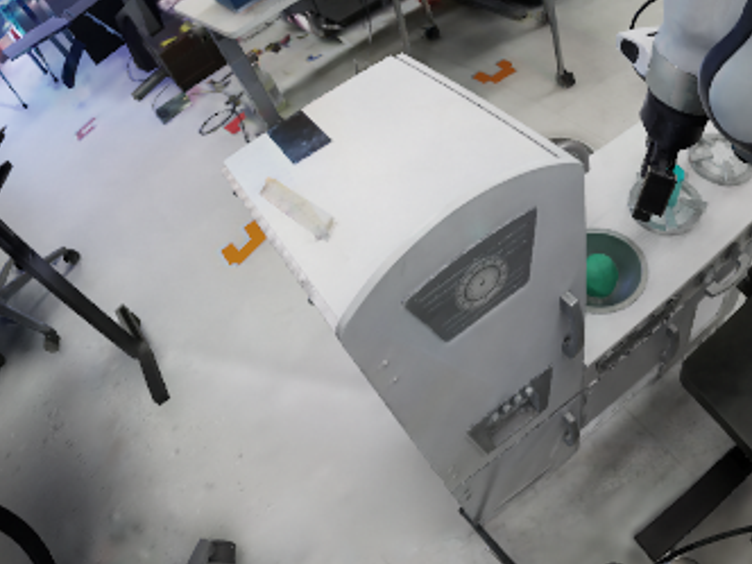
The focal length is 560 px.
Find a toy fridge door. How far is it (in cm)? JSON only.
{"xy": [460, 363], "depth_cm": 55.5}
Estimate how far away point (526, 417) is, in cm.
78.3
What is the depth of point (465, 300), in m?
0.475
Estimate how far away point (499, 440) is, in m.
0.779
